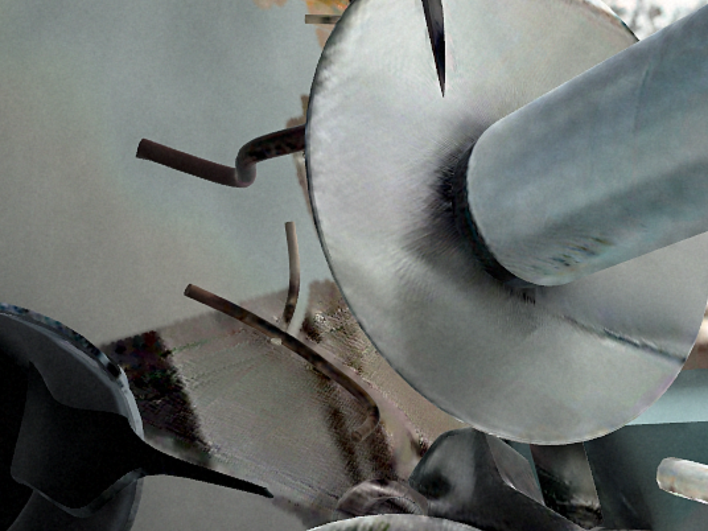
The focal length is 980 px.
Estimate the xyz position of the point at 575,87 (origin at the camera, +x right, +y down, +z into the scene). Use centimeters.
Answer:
(4.4, -3.6, 19.7)

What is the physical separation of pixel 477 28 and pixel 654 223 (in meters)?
0.08

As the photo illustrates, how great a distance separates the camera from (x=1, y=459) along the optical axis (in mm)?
283

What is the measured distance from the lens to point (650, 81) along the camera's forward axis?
0.17 m

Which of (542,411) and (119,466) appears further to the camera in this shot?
(542,411)

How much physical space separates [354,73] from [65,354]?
0.297ft

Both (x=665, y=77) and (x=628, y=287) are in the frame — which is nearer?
(x=665, y=77)

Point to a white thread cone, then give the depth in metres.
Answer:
(643, 108), 0.176 metres

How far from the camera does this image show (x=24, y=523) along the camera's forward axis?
0.23m

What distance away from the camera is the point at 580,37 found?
0.26 m

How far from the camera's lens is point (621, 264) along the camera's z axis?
251mm

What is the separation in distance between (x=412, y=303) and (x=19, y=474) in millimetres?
103

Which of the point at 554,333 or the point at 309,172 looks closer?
the point at 309,172

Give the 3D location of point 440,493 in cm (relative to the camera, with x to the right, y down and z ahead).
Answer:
(2.3, 6.2, 26.6)

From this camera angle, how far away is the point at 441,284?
0.22 meters

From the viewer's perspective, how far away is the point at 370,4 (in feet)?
0.74

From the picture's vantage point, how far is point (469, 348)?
220mm

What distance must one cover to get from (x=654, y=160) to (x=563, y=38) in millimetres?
89
